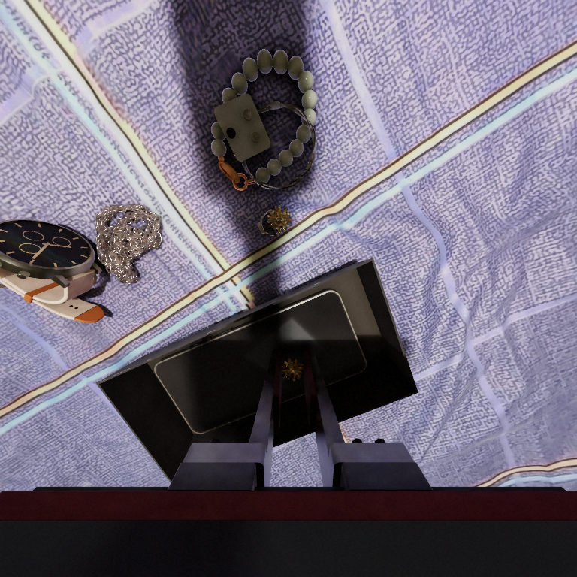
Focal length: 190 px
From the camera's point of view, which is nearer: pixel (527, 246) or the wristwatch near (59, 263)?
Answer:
the wristwatch near (59, 263)
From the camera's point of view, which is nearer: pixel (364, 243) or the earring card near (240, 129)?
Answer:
the earring card near (240, 129)
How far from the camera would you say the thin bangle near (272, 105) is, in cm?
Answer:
about 11.8cm
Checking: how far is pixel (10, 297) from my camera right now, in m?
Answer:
about 0.145m
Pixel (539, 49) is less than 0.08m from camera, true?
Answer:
no
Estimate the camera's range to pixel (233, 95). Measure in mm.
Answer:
about 114mm
